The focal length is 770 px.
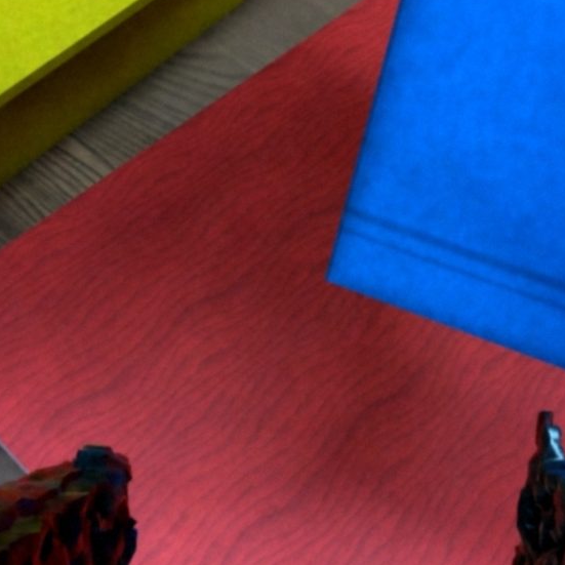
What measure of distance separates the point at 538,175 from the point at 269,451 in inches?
7.02

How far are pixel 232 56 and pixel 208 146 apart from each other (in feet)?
0.669

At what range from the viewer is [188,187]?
34.7 cm

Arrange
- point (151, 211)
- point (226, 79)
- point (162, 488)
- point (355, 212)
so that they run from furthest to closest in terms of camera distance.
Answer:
point (226, 79) > point (151, 211) > point (162, 488) > point (355, 212)

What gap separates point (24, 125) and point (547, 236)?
37.5 cm

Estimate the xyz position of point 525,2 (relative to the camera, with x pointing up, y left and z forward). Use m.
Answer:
(0.046, -0.040, 0.125)

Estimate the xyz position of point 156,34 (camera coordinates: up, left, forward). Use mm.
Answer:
(162, 83, 505)

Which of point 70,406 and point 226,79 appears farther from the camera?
point 226,79

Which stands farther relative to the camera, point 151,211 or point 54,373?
point 151,211

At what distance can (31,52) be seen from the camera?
0.415m

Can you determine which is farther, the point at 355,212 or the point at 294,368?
the point at 294,368

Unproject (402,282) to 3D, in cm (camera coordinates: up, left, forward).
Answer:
(0.0, -2.5, 16.0)

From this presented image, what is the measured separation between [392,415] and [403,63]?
0.188m

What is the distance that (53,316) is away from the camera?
30.8cm

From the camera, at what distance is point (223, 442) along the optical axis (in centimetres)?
28.8

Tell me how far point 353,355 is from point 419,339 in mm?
30

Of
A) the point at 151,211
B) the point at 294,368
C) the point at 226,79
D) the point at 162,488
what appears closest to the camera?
the point at 162,488

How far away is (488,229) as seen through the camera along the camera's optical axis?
0.483 ft

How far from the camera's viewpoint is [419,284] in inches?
6.24

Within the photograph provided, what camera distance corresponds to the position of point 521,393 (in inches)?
12.22

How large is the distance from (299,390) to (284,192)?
97mm

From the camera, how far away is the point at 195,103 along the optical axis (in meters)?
0.516

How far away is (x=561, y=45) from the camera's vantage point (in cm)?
12.6
